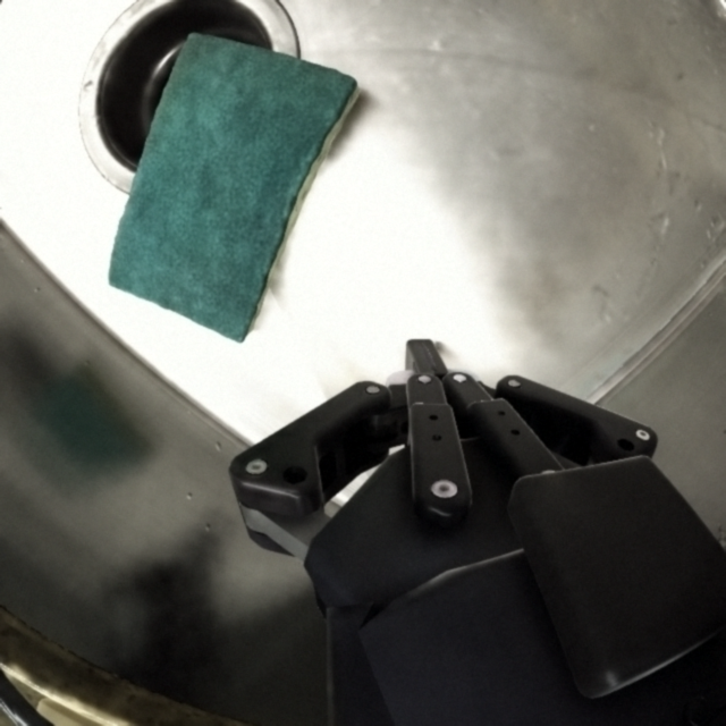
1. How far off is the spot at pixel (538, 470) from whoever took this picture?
I'd estimate 76 mm.
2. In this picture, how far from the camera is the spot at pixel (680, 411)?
I'd say 132 mm.
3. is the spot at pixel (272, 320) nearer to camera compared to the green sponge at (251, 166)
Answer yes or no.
No
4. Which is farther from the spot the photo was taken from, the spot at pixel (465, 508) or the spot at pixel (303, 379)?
The spot at pixel (303, 379) is farther.
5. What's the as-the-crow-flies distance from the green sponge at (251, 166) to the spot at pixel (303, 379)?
That's roughly 101 mm.
